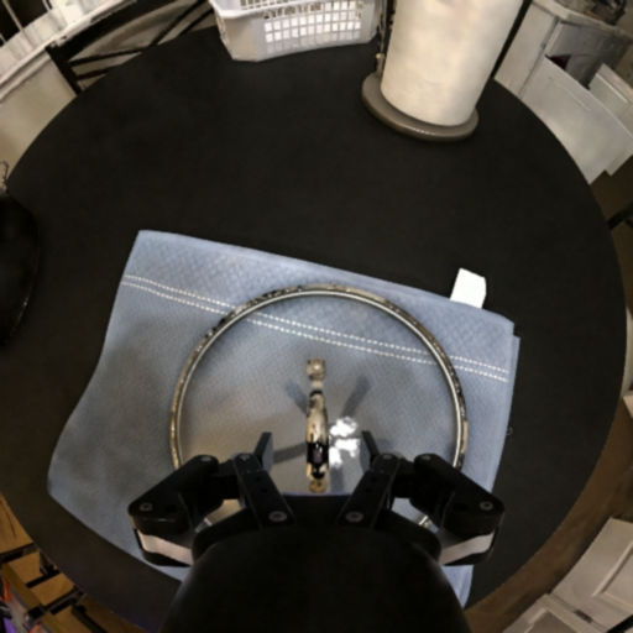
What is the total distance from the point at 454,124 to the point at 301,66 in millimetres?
251

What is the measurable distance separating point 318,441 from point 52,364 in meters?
0.314

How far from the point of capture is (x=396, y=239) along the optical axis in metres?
0.292

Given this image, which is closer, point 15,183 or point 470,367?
point 470,367

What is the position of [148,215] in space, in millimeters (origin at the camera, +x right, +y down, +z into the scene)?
(-189, -114, 302)

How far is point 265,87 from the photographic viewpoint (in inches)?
14.01

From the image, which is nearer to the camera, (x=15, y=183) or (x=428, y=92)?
(x=428, y=92)

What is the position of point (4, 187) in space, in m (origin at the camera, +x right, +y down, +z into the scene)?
(-0.414, -0.171, 0.234)

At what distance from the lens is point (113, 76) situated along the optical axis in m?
0.396

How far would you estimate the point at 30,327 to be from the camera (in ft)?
0.889

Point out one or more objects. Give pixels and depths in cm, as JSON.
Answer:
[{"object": "paper towel holder", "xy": [413, 124], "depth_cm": 31.8}, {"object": "black chair", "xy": [76, 79], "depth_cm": 40.9}, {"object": "white plastic basket", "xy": [250, 30], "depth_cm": 31.5}]

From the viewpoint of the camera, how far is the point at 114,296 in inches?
11.00

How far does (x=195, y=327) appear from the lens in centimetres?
26.8

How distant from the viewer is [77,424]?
234mm

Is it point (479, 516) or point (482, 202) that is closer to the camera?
point (479, 516)

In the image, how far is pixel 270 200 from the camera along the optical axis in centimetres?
30.4

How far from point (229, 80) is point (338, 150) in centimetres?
23.2

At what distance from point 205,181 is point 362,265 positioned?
0.655 feet
